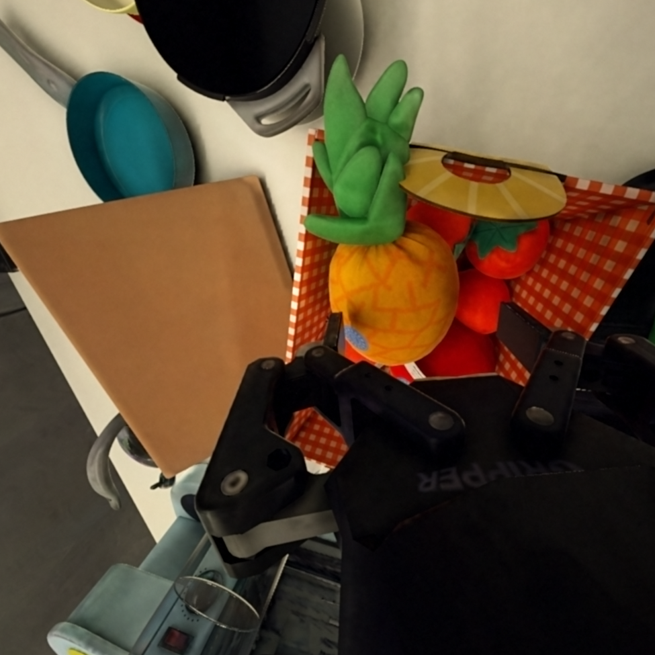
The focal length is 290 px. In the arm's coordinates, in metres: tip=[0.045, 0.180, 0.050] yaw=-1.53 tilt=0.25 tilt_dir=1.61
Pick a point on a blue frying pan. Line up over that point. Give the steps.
Blue frying pan: at (109, 125)
Going straight down, the gripper lands at: (422, 278)
Offset right in the image ≈ -0.298 m
Offset up in the image ≈ 0.137 m
Image right, in the arm's axes = (cos(yaw), sin(yaw)) = (cos(-1.53), sin(-1.53)) = (0.041, -0.999)
Image up, in the arm's axes = (-sin(yaw), cos(yaw)) = (0.999, 0.041)
Move = offset right * image right + offset up * image up = -0.298 * (0.041, -0.999) + 0.137 * (0.999, 0.041) = (0.125, 0.303) m
Target = tip + move = (0.045, 0.180) + (0.125, 0.303) = (0.170, 0.483) m
Distance to move = sqrt(0.125^2 + 0.303^2) = 0.328 m
Lined up before moving (within 0.02 m)? 0.328 >= 0.02, so no
